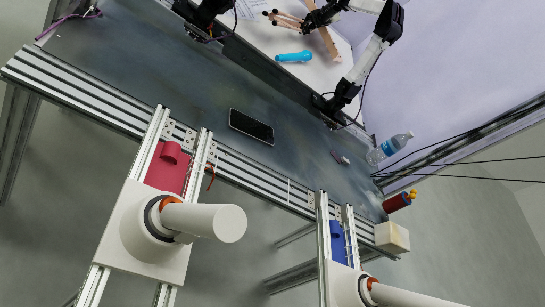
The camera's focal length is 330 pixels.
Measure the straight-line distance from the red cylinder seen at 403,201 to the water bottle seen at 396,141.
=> 23.8 centimeters.
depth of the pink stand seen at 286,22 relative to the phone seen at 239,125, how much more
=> 36.6 centimeters.
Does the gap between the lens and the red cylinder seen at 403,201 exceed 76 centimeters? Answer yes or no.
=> Yes.
